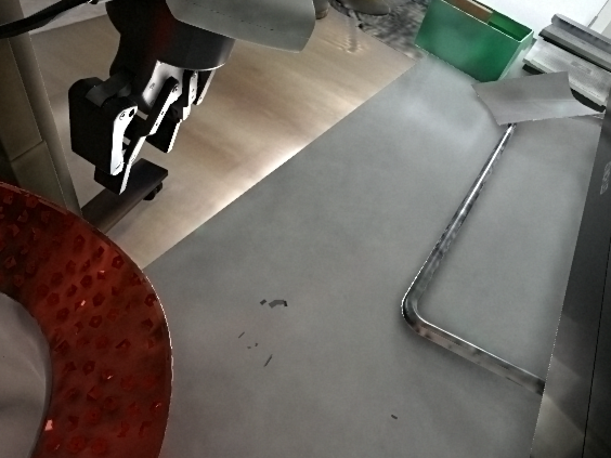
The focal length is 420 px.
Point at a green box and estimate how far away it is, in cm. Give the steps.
Location: (460, 47)
Edge pixels: (425, 13), (515, 60)
Span in the image = √((515 - 425)² + (60 - 13)²) = 102 px
Actual span ≈ 14.6 cm
Depth = focal length · actual span / span in the image = 420 · 14.6 / 102 = 60.1 cm
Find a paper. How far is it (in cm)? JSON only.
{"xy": [538, 102], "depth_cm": 59.0}
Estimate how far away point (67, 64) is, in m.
1.347
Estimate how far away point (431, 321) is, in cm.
32.2
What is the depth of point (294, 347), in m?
0.278
